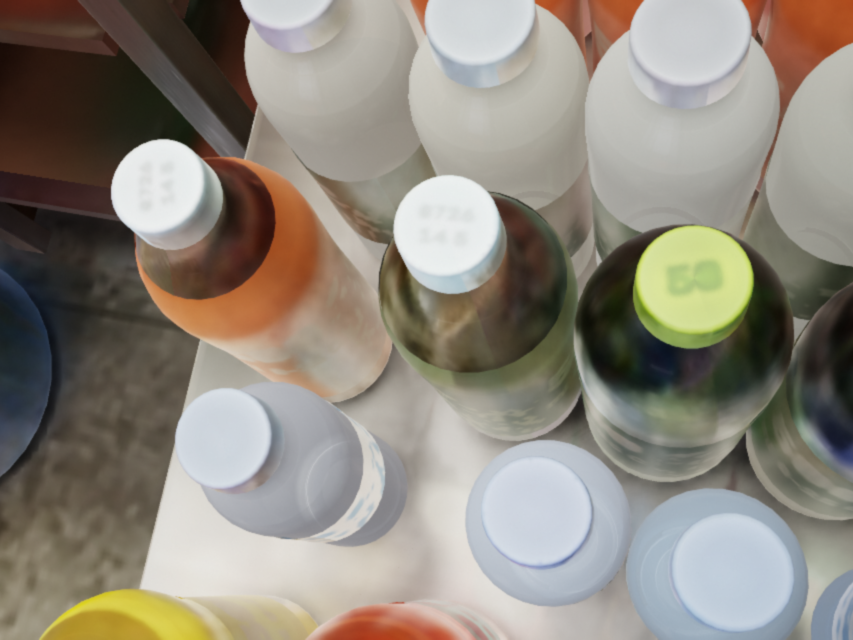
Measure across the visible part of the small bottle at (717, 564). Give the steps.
Actual span ~ 5.3 cm
Edges: (626, 564), (807, 564)
Span in the image = 807 - 626 = 181 px
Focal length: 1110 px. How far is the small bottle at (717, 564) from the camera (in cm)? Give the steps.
Depth = focal length * actual span / span in the image = 1110 * 5.3 / 181 = 32.5 cm
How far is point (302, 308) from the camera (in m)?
0.39
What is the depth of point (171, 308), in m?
0.38
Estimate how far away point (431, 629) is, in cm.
34.8
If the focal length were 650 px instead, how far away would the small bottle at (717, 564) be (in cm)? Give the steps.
Depth = focal length * actual span / span in the image = 650 * 5.3 / 181 = 19.0 cm
